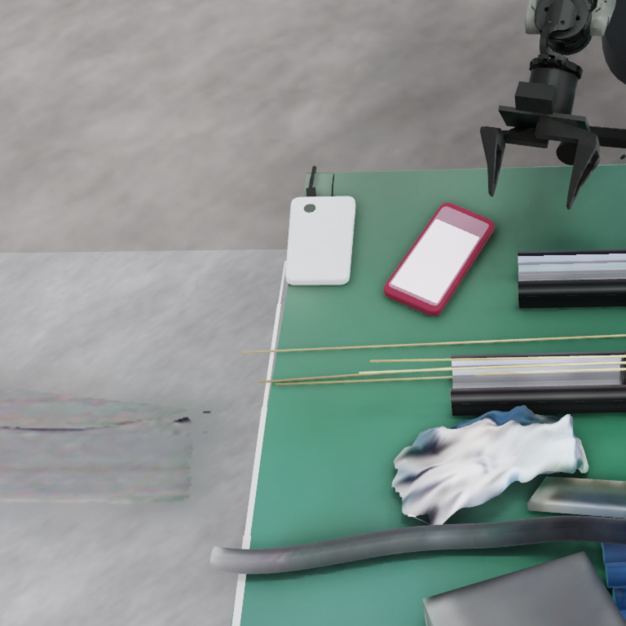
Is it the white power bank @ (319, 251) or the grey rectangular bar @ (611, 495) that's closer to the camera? grey rectangular bar
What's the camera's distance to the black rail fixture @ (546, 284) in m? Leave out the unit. 1.75
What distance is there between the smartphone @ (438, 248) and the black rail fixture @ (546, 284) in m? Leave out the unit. 0.17
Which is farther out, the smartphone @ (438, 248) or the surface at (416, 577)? smartphone @ (438, 248)
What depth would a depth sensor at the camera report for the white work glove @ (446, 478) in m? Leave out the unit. 1.59
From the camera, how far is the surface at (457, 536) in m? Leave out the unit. 1.54
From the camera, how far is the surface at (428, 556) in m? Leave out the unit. 1.56
